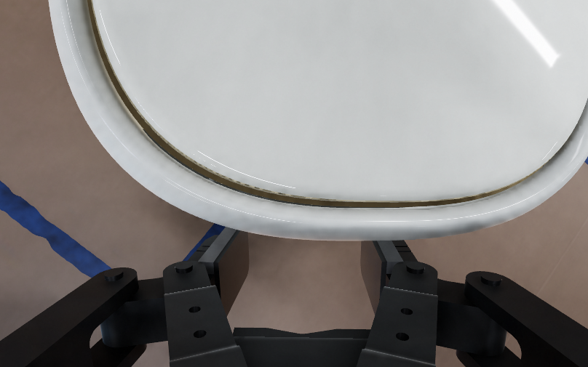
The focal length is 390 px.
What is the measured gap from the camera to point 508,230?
249mm

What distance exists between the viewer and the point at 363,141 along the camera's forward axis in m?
0.08

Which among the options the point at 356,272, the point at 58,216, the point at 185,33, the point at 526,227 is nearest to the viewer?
the point at 185,33

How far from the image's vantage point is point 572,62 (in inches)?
3.67

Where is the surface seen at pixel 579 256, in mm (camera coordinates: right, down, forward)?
(187, 48, 260)

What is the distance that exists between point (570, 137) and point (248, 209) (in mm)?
80

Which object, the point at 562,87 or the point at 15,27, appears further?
the point at 15,27

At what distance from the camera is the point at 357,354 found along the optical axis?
7.8 centimetres

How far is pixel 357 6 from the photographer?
0.08 m

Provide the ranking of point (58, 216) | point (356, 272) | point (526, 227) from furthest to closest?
1. point (526, 227)
2. point (356, 272)
3. point (58, 216)

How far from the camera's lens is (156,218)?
0.20 meters

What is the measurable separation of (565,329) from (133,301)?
10.4cm

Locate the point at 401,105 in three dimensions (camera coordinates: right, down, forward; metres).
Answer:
(0.022, -0.016, 0.082)

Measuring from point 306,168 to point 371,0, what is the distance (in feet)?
0.12

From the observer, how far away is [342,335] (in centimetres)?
8.5

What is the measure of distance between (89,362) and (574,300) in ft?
0.94

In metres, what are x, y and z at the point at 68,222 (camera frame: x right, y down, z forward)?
(-0.113, 0.019, 0.193)

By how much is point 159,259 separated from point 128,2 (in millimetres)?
153

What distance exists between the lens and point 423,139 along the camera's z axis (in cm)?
8.3

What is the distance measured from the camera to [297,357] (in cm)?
7.7

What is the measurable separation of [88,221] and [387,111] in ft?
0.56

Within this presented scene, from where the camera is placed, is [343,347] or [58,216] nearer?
[343,347]

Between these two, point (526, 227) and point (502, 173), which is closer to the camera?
point (502, 173)
